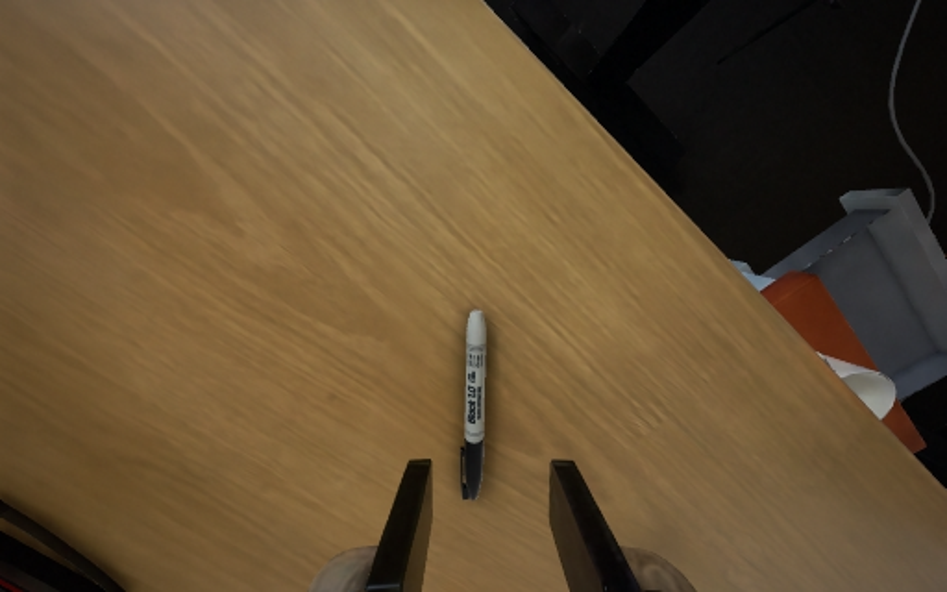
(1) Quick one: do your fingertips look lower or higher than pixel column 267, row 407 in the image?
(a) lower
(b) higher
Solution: (a)
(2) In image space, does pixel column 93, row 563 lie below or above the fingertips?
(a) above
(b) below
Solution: (b)
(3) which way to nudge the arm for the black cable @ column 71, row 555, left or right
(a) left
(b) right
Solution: (a)
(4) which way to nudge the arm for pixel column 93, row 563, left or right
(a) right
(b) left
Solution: (b)
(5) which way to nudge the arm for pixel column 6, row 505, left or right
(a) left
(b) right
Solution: (a)
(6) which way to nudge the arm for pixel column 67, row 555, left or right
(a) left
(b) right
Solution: (a)
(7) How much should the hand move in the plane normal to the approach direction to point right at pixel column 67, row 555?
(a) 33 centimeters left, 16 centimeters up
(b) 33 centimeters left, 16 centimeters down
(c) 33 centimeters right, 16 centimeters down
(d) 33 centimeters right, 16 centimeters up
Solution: (b)
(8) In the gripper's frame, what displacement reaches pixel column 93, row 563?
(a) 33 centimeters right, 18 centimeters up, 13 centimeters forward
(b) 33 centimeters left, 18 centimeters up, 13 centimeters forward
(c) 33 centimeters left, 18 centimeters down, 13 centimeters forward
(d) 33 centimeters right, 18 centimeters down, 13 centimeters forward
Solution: (c)
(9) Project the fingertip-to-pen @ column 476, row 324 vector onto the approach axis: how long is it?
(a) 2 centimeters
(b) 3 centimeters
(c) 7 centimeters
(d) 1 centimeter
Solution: (c)
